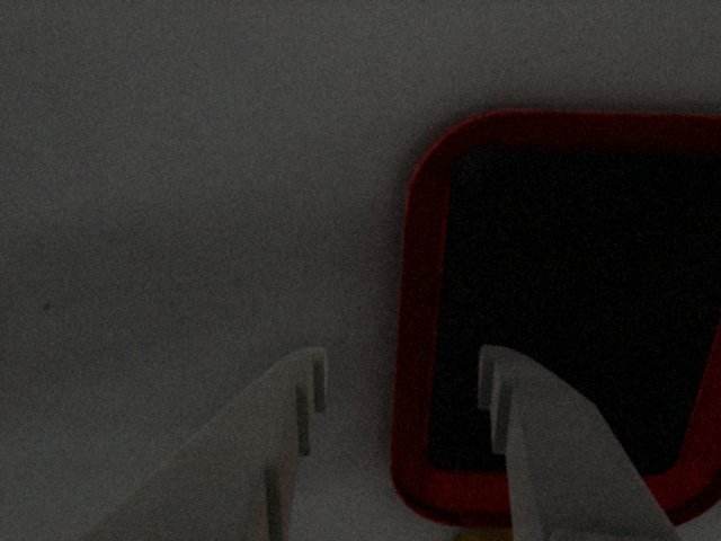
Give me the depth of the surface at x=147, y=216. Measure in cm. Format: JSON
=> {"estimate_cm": 13}
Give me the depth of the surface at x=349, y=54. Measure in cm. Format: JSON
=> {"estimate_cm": 12}
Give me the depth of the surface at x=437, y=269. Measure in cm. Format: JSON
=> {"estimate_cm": 14}
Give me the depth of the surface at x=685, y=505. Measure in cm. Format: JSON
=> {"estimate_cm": 16}
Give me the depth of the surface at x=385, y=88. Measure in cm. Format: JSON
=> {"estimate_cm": 12}
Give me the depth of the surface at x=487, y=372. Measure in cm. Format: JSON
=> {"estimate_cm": 10}
